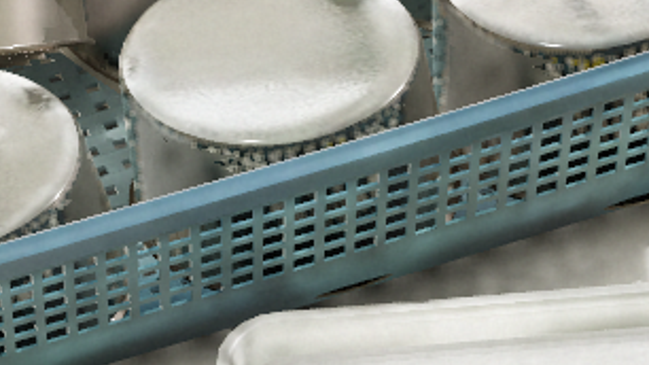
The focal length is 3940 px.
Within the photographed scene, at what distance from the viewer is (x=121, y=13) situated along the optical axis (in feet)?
3.710

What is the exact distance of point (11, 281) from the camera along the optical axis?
1037 millimetres

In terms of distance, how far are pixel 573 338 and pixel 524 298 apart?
0.70 inches

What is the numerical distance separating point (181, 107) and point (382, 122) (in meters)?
0.054

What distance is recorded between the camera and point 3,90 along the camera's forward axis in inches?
42.08

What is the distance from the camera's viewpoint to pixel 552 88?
1020mm

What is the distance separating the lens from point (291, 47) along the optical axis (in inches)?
42.29

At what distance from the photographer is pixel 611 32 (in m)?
1.068

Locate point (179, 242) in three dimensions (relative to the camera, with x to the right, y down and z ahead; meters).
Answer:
(-0.038, 0.016, 1.023)

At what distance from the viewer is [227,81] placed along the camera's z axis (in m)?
1.066

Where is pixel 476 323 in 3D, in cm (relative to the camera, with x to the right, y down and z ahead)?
(4.1, 3.8, 105.3)

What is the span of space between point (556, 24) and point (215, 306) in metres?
0.121

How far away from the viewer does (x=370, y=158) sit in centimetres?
101.0

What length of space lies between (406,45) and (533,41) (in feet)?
0.113

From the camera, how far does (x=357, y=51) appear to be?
3.513 feet

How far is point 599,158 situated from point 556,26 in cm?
4.0

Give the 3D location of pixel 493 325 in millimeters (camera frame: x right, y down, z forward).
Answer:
(45, 38, 1054)

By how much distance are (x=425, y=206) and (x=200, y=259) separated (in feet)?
0.256
